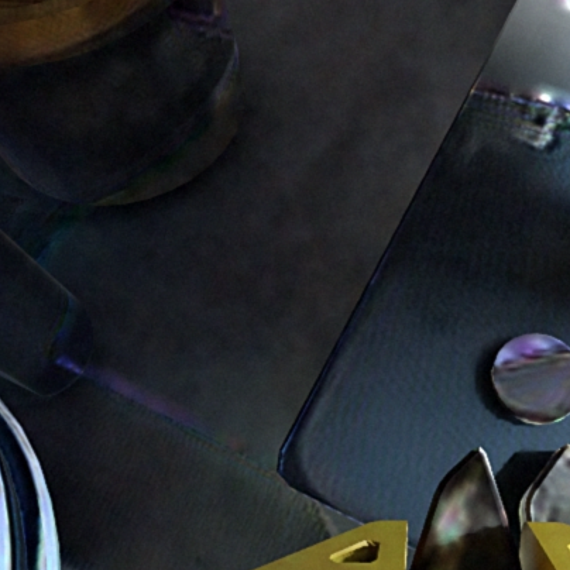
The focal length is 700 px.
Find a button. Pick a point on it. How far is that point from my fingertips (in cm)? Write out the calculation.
Where the fingertips would meet: at (461, 550), depth ~ 9.9 cm
Button: at (548, 384), depth ~ 15.6 cm
Forward = object depth - fingertip depth = 15.6 - 9.9 = 5.7 cm
Right of the fingertips ~ 2.5 cm
Down from the fingertips ~ -1.5 cm
Straight-line distance = sqrt(forward**2 + right**2 + down**2) = sqrt(5.7**2 + 2.5**2 + (-1.5)**2) = 6.4 cm
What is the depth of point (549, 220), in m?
0.178
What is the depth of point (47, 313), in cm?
23.1
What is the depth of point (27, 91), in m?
0.226
